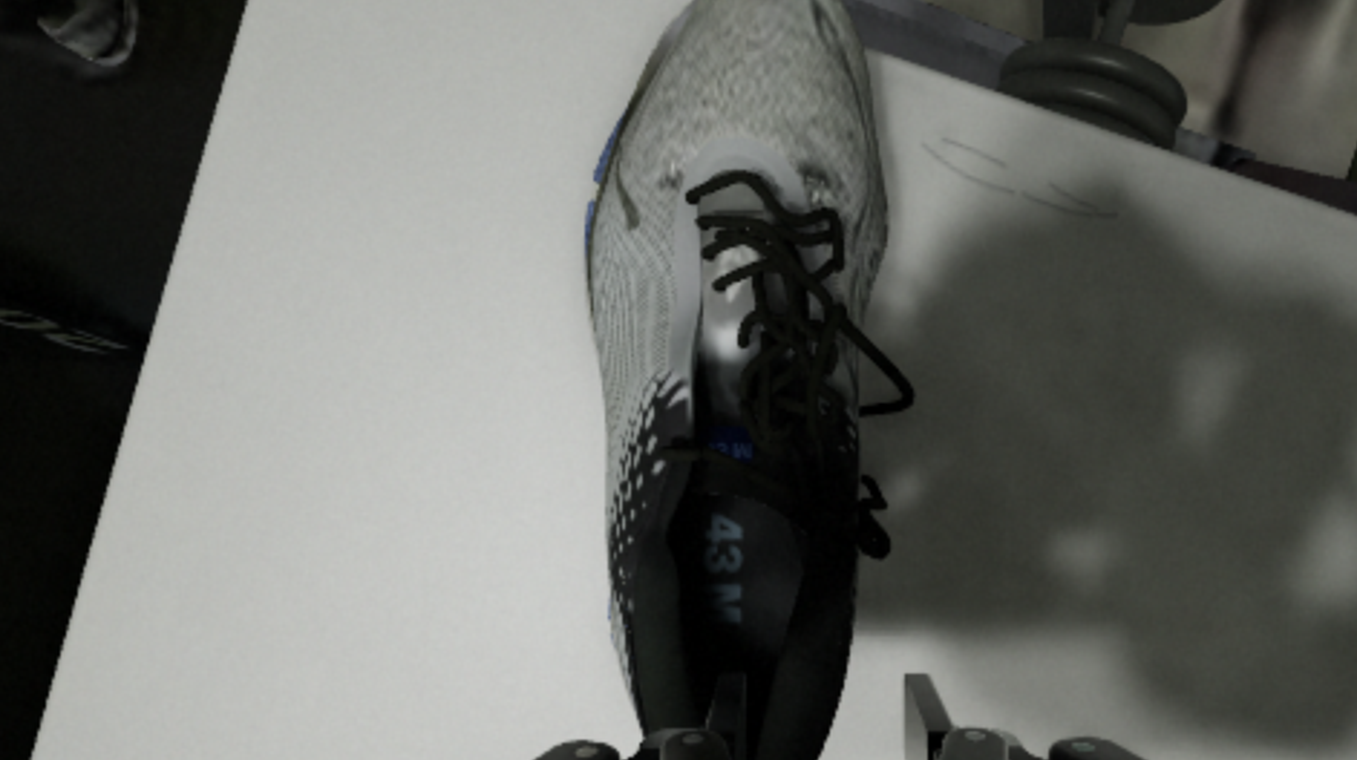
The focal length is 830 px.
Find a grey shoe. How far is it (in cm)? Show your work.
Pixel: (736, 154)
Endpoints: (605, 400), (907, 378)
Apparent span = sqrt((907 - 605)**2 + (400 - 378)**2) = 303 px
Real span ~ 9.7 cm
Depth = focal length * real span / apparent span = 830 * 9.7 / 303 = 26.6 cm
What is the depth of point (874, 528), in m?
0.24
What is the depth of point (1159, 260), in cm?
33.6
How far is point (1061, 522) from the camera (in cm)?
33.9
